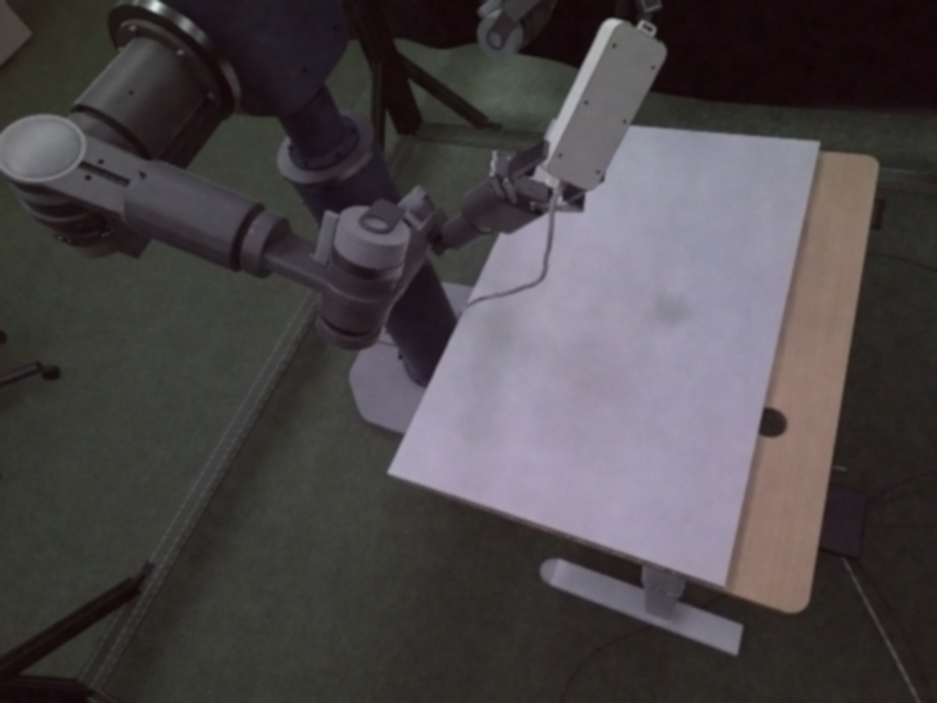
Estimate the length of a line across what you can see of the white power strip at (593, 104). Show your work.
Real size ≈ 7.4 cm
Edges: (569, 92), (630, 123)
Apparent size = √((630 - 569)² + (123 - 92)²) = 68 px
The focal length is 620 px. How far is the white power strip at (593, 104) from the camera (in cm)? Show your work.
Depth = focal length · real size / apparent size = 620 · 7.4 / 68 = 67.5 cm
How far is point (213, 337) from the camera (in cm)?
207.8
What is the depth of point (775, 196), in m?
1.061
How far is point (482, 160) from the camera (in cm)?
220.1
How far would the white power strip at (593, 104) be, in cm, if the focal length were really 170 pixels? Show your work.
Depth = focal length · real size / apparent size = 170 · 7.4 / 68 = 18.5 cm
